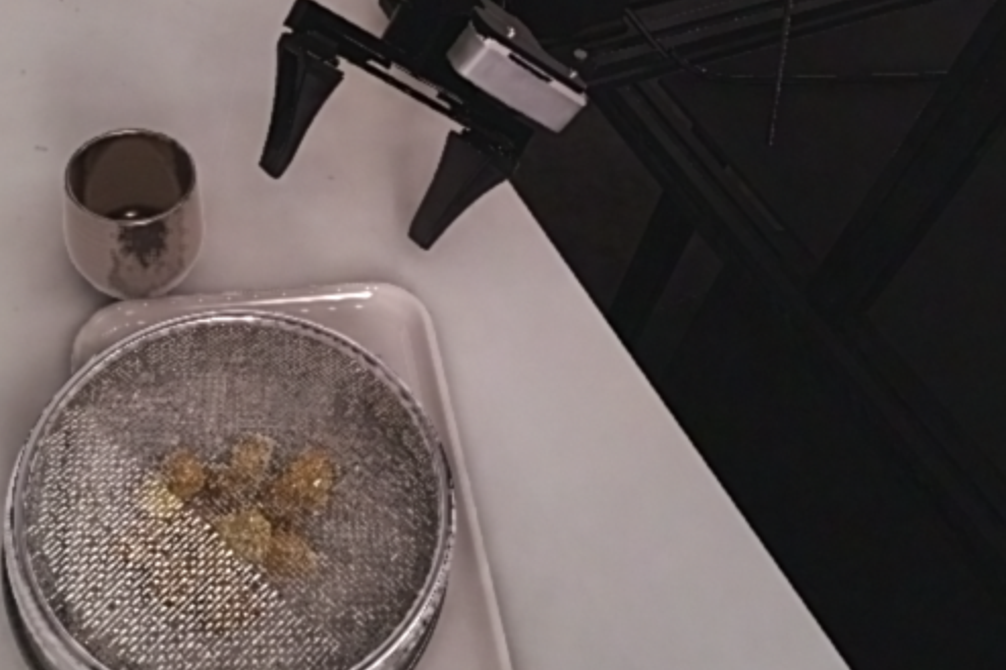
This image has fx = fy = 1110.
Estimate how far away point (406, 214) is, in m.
0.686
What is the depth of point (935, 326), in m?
0.707
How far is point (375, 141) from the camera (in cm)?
72.4
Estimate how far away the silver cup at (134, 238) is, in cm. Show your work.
Actual span ~ 9.2 cm
Opposite edges: (134, 128), (134, 299)
Apparent span = 299 - 128 = 171 px
Depth = focal length * actual span / apparent span = 1110 * 9.2 / 171 = 59.7 cm
